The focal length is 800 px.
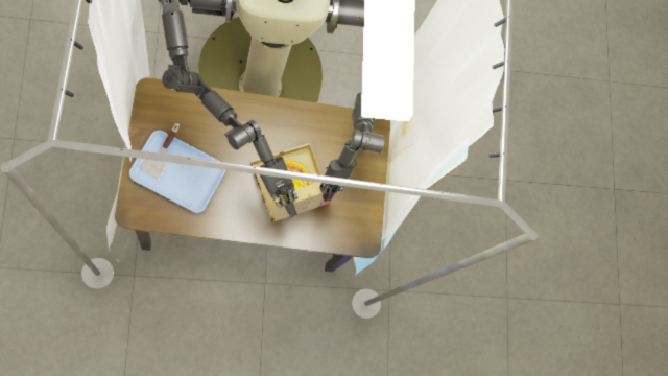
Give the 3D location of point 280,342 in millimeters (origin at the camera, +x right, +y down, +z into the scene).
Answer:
(-249, 714, 3703)

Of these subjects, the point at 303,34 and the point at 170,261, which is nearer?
the point at 303,34

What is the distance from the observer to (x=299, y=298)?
376.4cm

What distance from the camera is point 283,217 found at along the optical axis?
118.97 inches

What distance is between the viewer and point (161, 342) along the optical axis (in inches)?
142.08

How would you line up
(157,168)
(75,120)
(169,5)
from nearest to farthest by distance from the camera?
(169,5) → (157,168) → (75,120)

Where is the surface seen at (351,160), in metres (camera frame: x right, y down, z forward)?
(0.057, -0.092, 2.647)

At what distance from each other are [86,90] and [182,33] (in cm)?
134.0

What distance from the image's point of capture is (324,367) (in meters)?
3.712

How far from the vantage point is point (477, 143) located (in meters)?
4.107

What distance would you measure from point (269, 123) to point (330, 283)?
3.247 feet

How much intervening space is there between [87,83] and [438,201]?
180.6cm

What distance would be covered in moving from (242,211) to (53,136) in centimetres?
129.4

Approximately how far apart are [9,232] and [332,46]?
1789mm

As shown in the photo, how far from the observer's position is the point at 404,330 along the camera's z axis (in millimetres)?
3818

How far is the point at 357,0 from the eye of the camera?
2.820m

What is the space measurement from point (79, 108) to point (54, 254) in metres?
0.702

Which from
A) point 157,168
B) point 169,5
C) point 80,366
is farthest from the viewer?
point 80,366

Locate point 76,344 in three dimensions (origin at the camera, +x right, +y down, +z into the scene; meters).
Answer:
(-1.142, 0.692, 3.543)

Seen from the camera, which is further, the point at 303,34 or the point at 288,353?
the point at 288,353

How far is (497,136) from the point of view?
413.6 cm

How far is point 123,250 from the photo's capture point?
3.671 metres

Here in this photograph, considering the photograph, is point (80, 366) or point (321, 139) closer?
point (321, 139)
